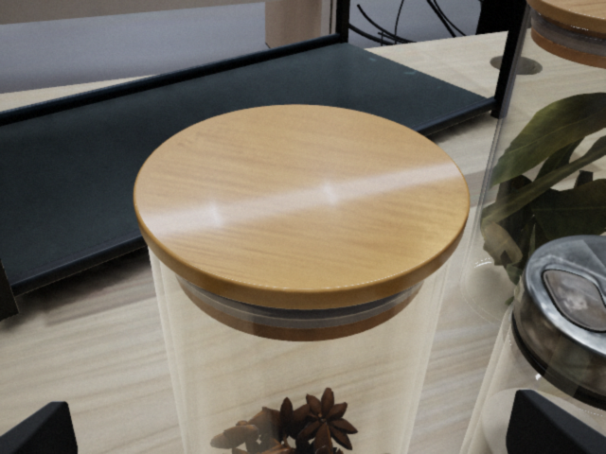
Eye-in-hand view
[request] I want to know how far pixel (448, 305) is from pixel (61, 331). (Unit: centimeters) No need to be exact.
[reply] Approximately 20 centimeters.
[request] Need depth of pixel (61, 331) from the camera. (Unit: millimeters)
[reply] Approximately 292 millimeters.
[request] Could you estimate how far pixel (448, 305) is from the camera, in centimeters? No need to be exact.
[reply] Approximately 31 centimeters.
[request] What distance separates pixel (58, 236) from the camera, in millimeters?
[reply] Approximately 325 millimeters.
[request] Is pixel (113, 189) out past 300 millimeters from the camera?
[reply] Yes.
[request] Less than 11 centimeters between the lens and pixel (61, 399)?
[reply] No.
